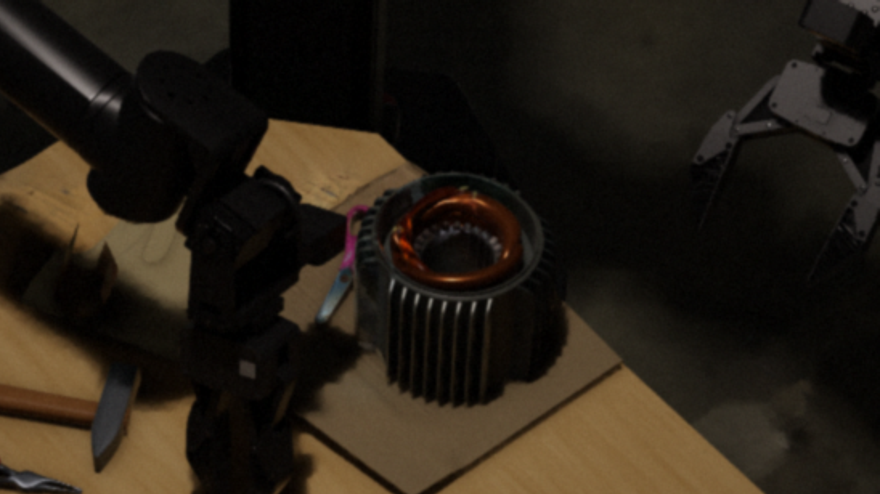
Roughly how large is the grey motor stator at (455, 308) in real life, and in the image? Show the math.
Real span: about 18.7 cm
Edge pixels: (455, 172), (455, 396)
Apparent span = 396 - 172 = 224 px
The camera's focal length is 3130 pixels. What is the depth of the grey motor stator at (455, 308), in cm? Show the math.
Distance from the camera = focal length * real span / apparent span = 3130 * 18.7 / 224 = 261.3 cm
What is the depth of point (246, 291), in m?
2.438
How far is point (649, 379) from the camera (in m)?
3.610
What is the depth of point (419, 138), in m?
3.408
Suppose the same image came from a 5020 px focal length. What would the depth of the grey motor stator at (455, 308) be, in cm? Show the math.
Distance from the camera = focal length * real span / apparent span = 5020 * 18.7 / 224 = 419.1 cm
